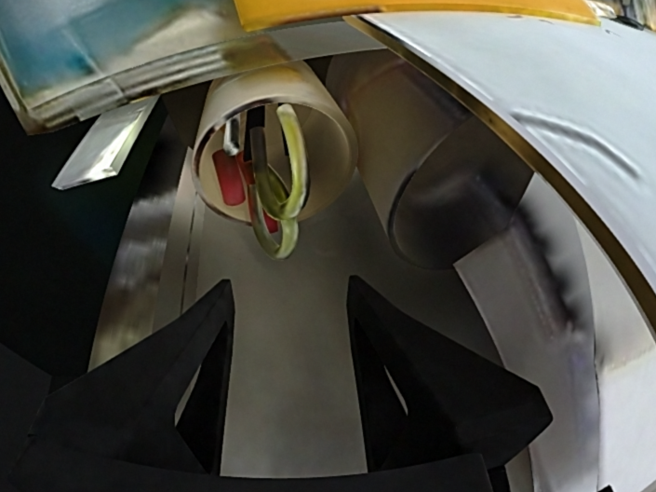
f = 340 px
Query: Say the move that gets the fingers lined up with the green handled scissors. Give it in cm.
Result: left 0.7 cm, up 1.3 cm
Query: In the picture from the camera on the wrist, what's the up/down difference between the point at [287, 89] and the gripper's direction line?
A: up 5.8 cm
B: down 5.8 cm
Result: A
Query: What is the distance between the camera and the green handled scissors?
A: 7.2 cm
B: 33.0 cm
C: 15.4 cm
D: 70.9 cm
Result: C
